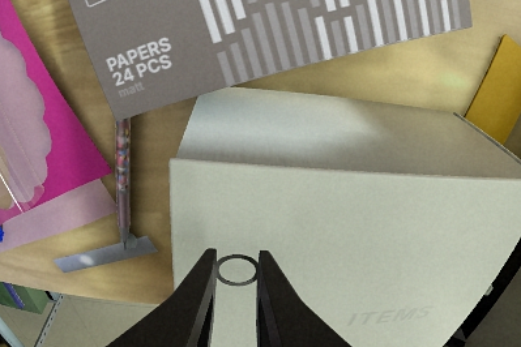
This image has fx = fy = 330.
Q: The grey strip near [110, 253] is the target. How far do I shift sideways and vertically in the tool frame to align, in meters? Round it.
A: Left 0.12 meters, then down 0.12 meters.
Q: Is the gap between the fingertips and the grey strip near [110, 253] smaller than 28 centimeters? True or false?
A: True.
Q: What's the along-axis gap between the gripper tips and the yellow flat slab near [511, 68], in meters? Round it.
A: 0.12 meters.
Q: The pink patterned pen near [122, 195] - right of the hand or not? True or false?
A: False.
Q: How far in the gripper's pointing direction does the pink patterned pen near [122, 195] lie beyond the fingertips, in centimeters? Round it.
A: 11 centimeters.
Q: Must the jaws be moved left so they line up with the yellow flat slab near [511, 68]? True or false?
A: False.
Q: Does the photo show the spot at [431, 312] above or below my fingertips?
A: Below.
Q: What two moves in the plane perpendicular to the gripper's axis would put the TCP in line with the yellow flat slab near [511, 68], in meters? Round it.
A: Right 0.21 meters, then up 0.05 meters.
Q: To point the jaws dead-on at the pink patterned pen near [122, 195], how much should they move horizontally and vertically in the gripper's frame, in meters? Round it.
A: Left 0.09 meters, then down 0.05 meters.
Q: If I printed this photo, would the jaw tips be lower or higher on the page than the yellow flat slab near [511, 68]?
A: Lower.
